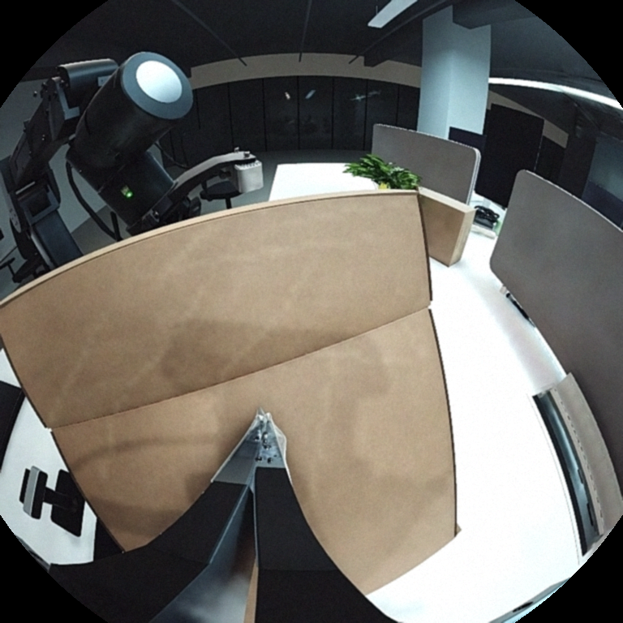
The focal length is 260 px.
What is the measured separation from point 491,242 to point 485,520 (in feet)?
3.165

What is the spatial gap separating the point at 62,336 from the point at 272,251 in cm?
8.4

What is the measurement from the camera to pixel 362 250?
0.096 m

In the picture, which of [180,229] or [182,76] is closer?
[180,229]

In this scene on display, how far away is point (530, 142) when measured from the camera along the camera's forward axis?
0.624 metres

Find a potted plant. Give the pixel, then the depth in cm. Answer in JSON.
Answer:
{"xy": [380, 170], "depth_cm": 54.1}

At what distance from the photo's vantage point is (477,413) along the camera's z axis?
354 millimetres

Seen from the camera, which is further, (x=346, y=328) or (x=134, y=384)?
(x=346, y=328)

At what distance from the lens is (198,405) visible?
83 mm

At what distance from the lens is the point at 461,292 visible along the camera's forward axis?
23.26 inches

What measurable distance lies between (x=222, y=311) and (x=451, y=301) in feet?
2.005

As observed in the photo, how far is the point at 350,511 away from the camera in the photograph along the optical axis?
96 millimetres

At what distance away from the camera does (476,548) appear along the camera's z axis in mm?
191

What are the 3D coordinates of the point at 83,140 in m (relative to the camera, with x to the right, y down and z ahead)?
(-0.154, -0.116, 0.096)

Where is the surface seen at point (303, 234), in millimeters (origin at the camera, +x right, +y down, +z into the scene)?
(-3, -27, 86)

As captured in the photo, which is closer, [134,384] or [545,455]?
[134,384]

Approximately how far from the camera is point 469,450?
0.309 metres

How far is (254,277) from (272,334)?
0.069 feet
